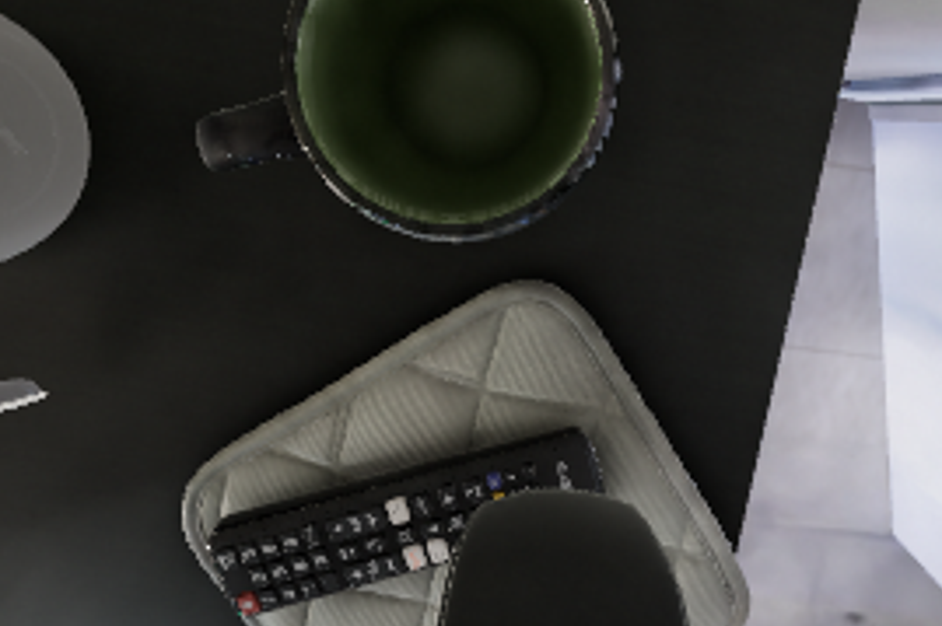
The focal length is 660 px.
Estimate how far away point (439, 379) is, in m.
0.29
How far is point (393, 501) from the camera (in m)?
0.27
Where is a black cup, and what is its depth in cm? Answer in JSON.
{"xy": [428, 61], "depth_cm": 27.2}
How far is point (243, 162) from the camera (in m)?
0.20
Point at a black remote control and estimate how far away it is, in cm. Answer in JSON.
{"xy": [390, 522], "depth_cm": 27.5}
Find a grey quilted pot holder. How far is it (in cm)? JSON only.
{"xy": [506, 337], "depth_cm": 28.8}
